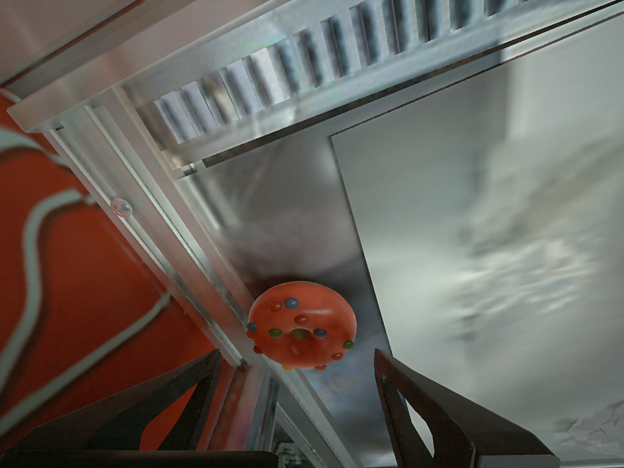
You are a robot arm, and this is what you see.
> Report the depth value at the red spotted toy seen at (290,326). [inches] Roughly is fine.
The red spotted toy seen at (290,326) sits about 5 inches away.
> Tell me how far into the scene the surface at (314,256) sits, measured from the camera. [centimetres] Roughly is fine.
Estimated at 13 centimetres.
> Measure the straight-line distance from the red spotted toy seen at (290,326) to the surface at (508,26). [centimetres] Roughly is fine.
They're about 16 centimetres apart.
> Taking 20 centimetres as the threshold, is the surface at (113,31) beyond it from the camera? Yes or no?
No.
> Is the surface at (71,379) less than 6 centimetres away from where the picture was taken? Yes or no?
No.
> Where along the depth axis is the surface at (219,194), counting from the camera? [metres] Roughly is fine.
Roughly 0.11 metres.
